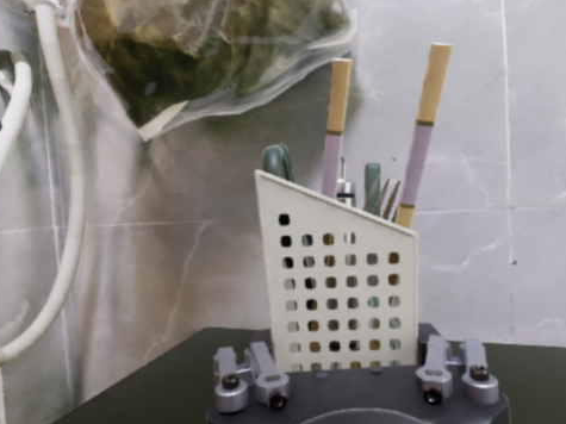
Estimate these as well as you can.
**Where along the depth axis is the wooden chopstick seen at (337, 64), counting from the camera in cm? Format: JSON**
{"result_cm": 14}

**Between the perforated utensil holder seen at (277, 193) and the wooden chopstick seen at (337, 64), how far is it in cm? Format: JSON**
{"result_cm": 6}

**Point (69, 250) from point (372, 279), distance in cm? Format: JSON**
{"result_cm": 36}

**How far is the perforated utensil holder seen at (277, 193) from where the picture was taken in cm? Format: JSON**
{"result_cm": 17}

**The green handled kitchen scissors seen at (278, 164): more than 7.7 centimetres from the lens or not? Format: JSON**
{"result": true}

**distance from camera to point (75, 187) in cm? Format: JSON**
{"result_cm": 43}

**Tell me the distance between point (414, 242) and the green handled kitchen scissors seen at (278, 164). Answer in cm. Format: JSON**
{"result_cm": 7}

**What is the depth value of point (69, 250) in cm? Format: JSON**
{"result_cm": 42}

